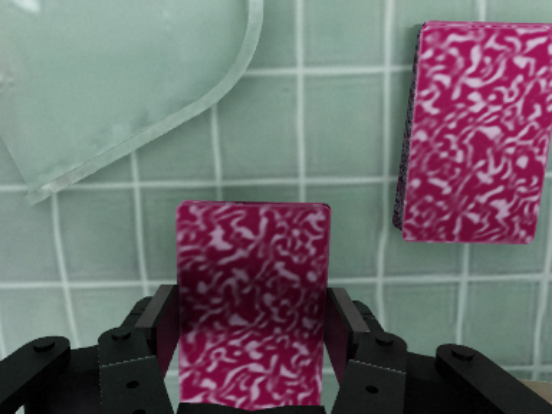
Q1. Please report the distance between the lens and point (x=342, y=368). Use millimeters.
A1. 120 millimeters

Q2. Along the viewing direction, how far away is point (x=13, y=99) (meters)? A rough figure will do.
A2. 0.16 meters

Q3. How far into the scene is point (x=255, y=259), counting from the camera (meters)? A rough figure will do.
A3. 0.15 meters

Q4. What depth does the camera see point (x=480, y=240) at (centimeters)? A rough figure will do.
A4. 17 centimeters

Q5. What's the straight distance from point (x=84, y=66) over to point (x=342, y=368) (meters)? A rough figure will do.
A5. 0.16 meters

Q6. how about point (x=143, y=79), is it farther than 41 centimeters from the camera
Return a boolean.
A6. false

